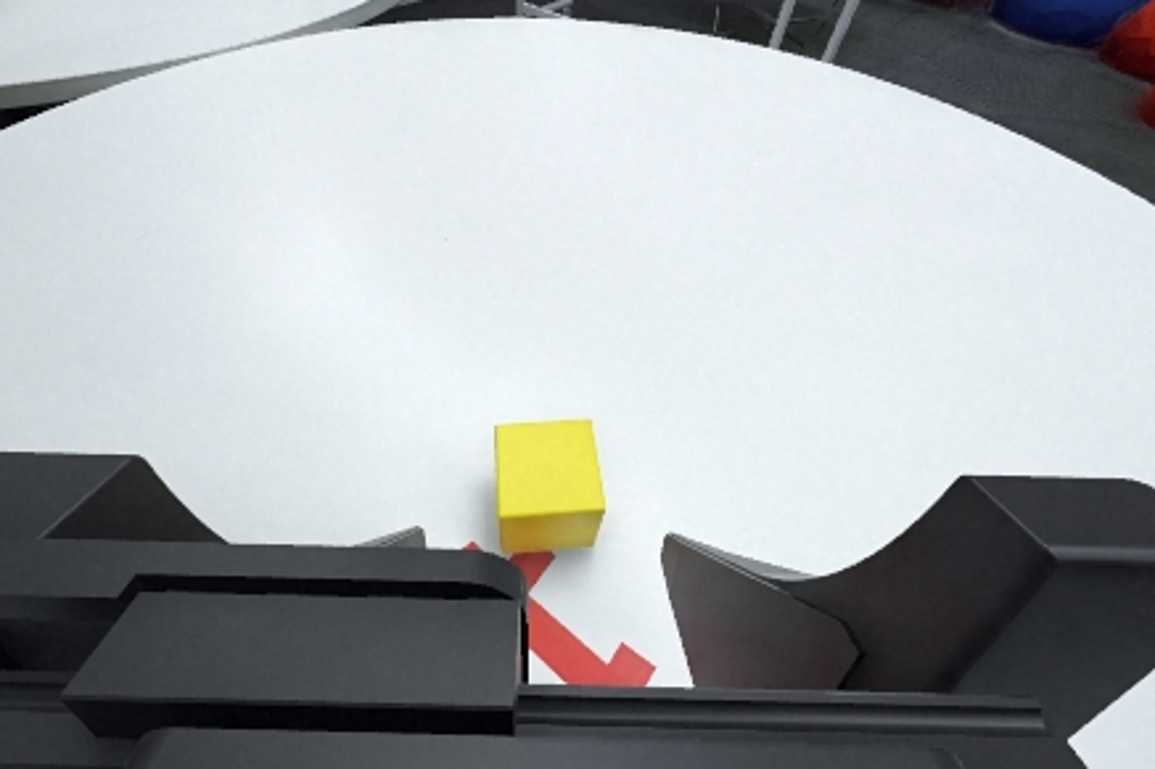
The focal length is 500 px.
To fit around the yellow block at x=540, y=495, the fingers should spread 1.9 inches.
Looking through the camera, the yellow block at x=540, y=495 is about 9.0 inches away.
